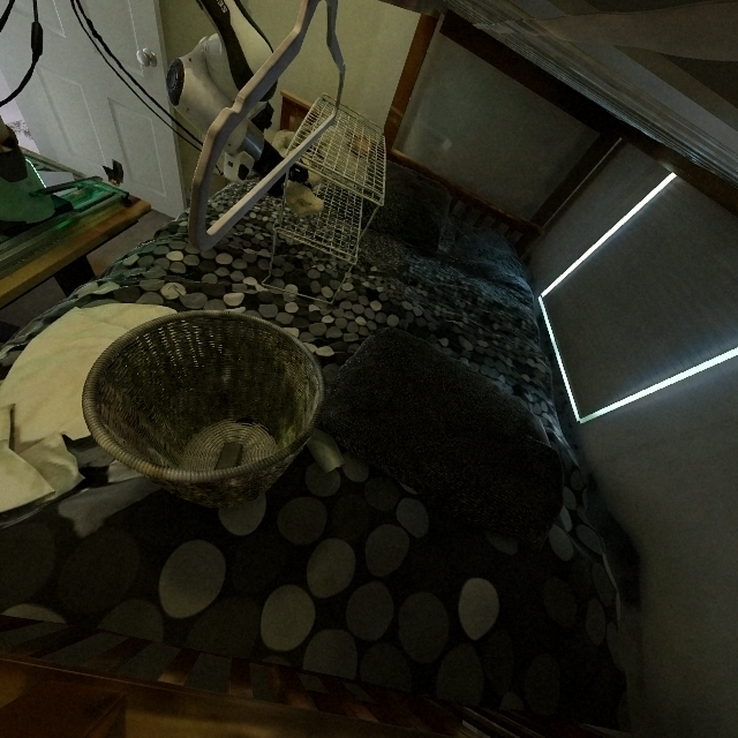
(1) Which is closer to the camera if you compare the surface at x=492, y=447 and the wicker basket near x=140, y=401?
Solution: the wicker basket near x=140, y=401
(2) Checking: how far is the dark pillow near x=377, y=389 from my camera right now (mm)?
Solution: 660 millimetres
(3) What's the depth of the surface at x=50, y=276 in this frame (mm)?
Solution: 735 millimetres
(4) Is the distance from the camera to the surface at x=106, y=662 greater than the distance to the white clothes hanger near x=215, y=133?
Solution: yes
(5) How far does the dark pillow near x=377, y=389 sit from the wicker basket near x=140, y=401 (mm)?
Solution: 430 millimetres
